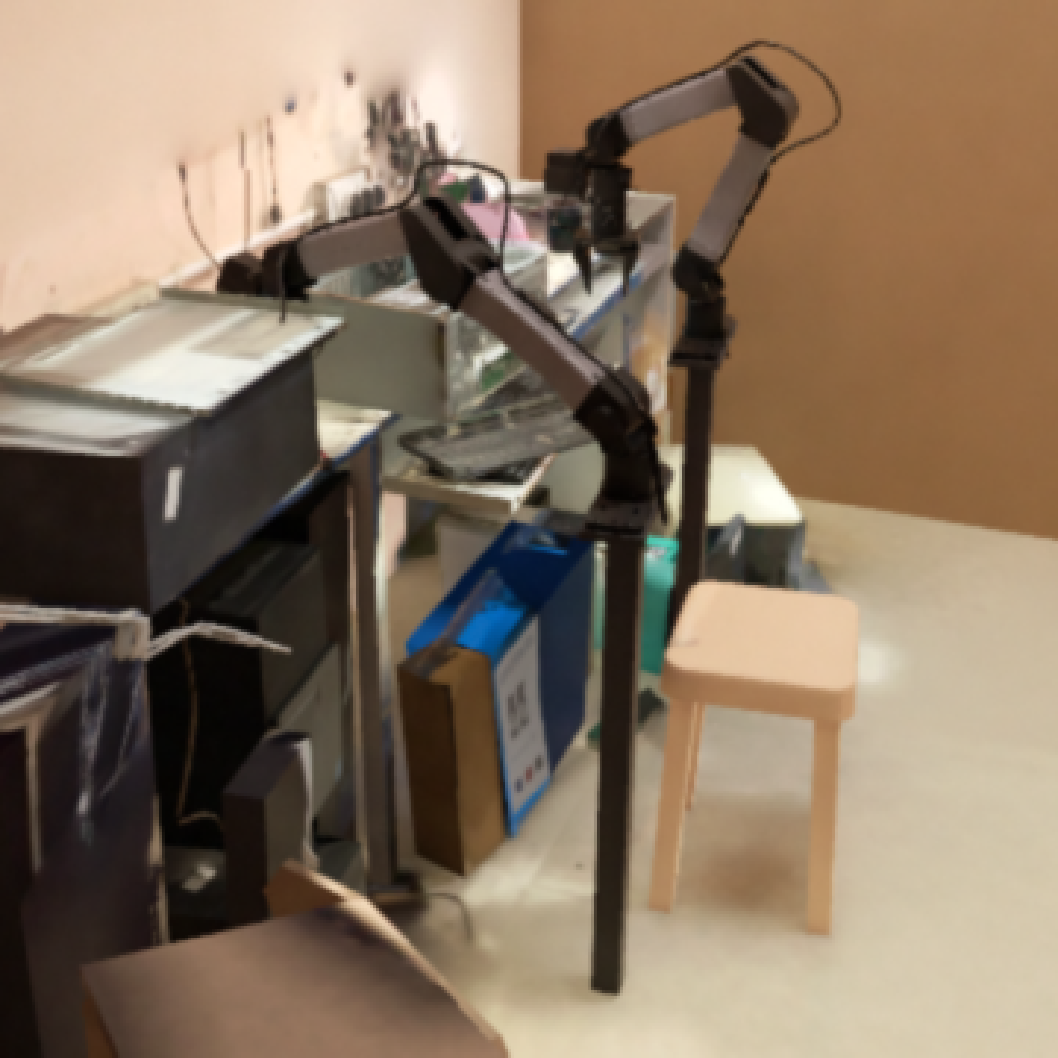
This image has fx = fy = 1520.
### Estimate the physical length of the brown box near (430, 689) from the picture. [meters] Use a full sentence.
At full length, the brown box near (430, 689) measures close to 0.39 m.

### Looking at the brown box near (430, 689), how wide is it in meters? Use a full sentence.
The estimated width of the brown box near (430, 689) is 0.16 m.

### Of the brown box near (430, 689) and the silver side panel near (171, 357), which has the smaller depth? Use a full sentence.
Of the brown box near (430, 689) and the silver side panel near (171, 357), the one in front from the camera's view is the silver side panel.

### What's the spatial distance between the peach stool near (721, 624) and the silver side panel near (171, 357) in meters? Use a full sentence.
The peach stool near (721, 624) and the silver side panel near (171, 357) sit about 0.95 m from each other.

